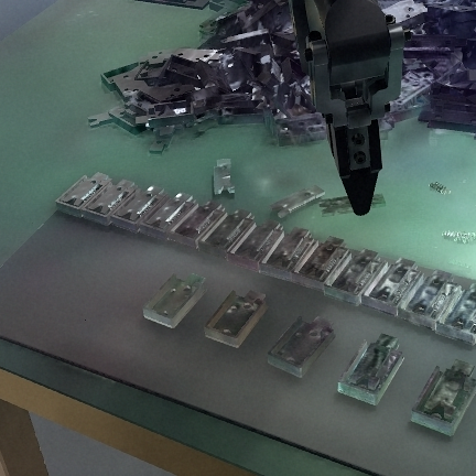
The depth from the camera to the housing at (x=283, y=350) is 18 in.
